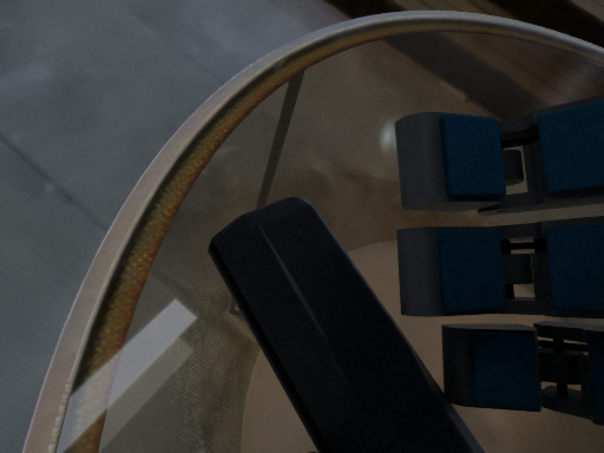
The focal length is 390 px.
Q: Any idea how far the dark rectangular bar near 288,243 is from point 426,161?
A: They're about 50 mm apart.
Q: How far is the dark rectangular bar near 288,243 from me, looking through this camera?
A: Maybe 126 mm.
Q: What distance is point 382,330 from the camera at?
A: Point 382,330 sits about 119 mm away.
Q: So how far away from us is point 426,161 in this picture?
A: Maybe 102 mm.
